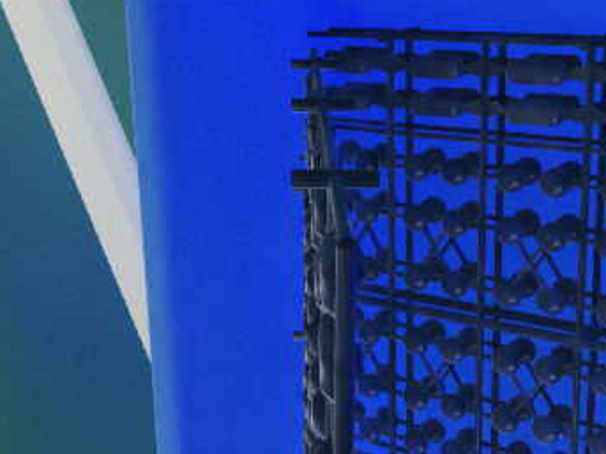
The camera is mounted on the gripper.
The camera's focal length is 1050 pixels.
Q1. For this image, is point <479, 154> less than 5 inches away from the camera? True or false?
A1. false

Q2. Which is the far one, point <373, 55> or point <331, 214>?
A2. point <373, 55>

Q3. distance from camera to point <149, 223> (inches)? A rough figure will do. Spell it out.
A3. twelve inches

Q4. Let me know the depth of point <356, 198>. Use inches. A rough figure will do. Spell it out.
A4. fourteen inches

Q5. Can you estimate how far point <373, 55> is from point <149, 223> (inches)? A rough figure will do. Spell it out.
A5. three inches

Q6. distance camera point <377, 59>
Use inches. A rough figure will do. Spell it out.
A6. thirteen inches

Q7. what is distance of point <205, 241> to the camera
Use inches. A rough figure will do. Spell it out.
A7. twelve inches

